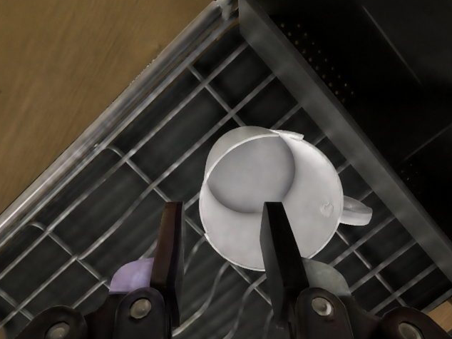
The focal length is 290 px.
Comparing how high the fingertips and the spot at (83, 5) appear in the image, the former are lower.
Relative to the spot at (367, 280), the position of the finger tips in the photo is higher.
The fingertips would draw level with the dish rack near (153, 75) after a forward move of 5.9 centimetres.
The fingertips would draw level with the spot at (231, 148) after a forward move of 3.4 centimetres.
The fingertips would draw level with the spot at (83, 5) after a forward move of 19.4 centimetres.
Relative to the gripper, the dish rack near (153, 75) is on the left.
